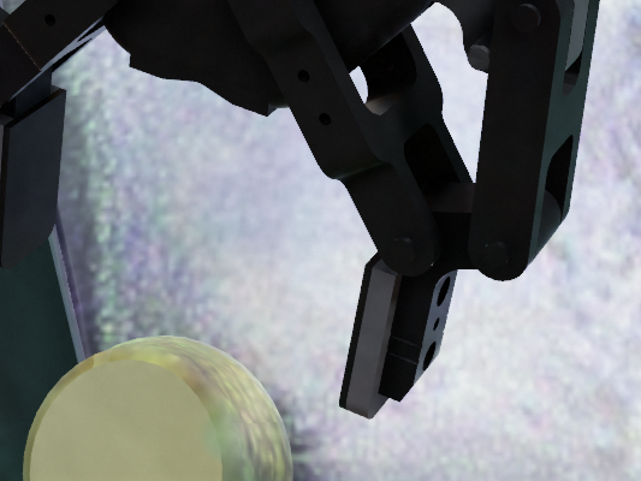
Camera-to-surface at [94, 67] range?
18.9 inches.
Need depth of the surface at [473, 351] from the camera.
17.9 inches.
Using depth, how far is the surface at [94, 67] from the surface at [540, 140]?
7.0 inches.
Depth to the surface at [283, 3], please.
13.2 inches.
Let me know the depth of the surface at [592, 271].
18.4 inches.
